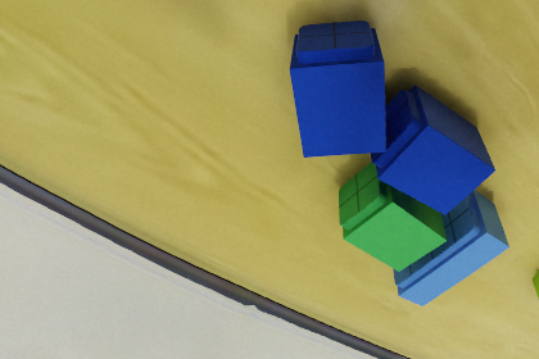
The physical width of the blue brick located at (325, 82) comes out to 3.2 cm.
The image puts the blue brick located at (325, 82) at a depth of 14.4 cm.
